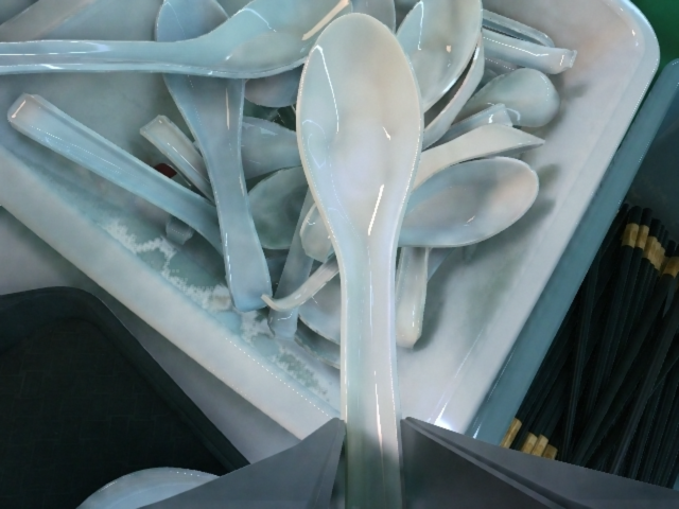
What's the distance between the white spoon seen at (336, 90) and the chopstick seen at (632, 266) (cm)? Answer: 26.7 cm
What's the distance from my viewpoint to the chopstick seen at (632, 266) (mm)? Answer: 277 mm
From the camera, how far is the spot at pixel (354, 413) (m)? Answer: 0.089 m
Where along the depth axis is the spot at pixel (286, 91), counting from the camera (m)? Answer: 0.197 m
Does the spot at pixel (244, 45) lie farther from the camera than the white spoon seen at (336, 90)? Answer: yes
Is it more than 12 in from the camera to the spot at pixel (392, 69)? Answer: no
